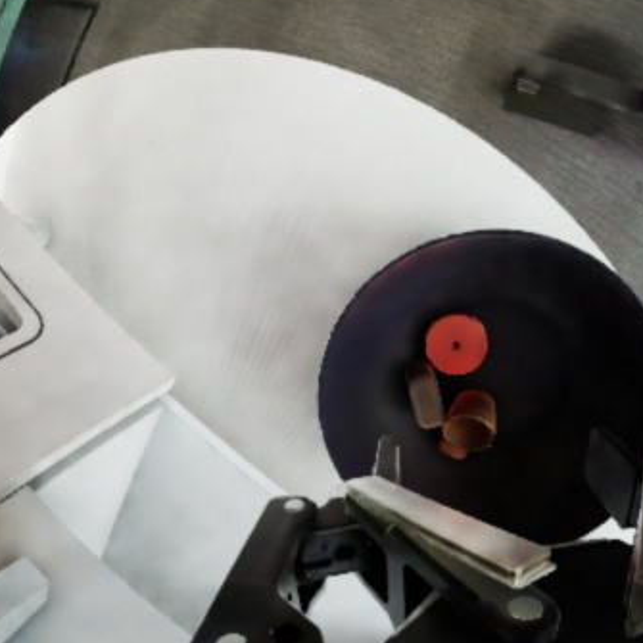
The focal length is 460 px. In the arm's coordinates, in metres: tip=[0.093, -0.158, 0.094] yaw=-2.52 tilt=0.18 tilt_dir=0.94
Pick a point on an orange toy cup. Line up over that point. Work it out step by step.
Orange toy cup: at (463, 423)
Where the gripper would land: (490, 365)
Offset right in the picture: about -0.015 m
Offset up in the picture: about -0.035 m
Picture right, in the arm's axes = (cos(yaw), sin(yaw)) = (cos(-2.52), sin(-2.52)) = (-0.813, -0.582)
Picture up, in the arm's axes = (-sin(yaw), cos(yaw)) = (0.582, -0.813)
Move = offset right * picture right + offset up * picture up = -0.015 * (-0.813, -0.582) + (-0.035) * (0.582, -0.813) = (-0.008, 0.037) m
Goal = tip + move = (0.093, -0.158) + (-0.008, 0.037) = (0.085, -0.121) m
Length of the move = sqrt((-0.008)^2 + 0.037^2) = 0.038 m
Lined up to begin with (within 0.02 m)? 0.038 >= 0.02, so no
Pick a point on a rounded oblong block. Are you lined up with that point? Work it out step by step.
Rounded oblong block: at (423, 407)
Where the gripper would land: (490, 365)
Offset right in the picture: about -0.036 m
Offset up in the picture: about -0.018 m
Picture right, in the arm's axes = (cos(yaw), sin(yaw)) = (cos(-2.52), sin(-2.52)) = (-0.813, -0.582)
Picture up, in the arm's axes = (-sin(yaw), cos(yaw)) = (0.582, -0.813)
Move = offset right * picture right + offset up * picture up = -0.036 * (-0.813, -0.582) + (-0.018) * (0.582, -0.813) = (0.019, 0.036) m
Goal = tip + move = (0.093, -0.158) + (0.019, 0.036) = (0.112, -0.122) m
Length of the move = sqrt(0.019^2 + 0.036^2) = 0.041 m
Lined up (within 0.02 m)? 0.041 >= 0.02, so no
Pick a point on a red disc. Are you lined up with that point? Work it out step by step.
Red disc: at (453, 325)
Where the gripper would land: (490, 365)
Offset right in the picture: about -0.021 m
Offset up in the picture: about 0.026 m
Picture right, in the arm's axes = (cos(yaw), sin(yaw)) = (cos(-2.52), sin(-2.52)) = (-0.813, -0.582)
Picture up, in the arm's axes = (-sin(yaw), cos(yaw)) = (0.582, -0.813)
Move = offset right * picture right + offset up * picture up = -0.021 * (-0.813, -0.582) + 0.026 * (0.582, -0.813) = (0.032, -0.009) m
Goal = tip + move = (0.093, -0.158) + (0.032, -0.009) = (0.125, -0.167) m
Length of the move = sqrt(0.032^2 + (-0.009)^2) = 0.033 m
Lined up (within 0.02 m)? 0.033 >= 0.02, so no
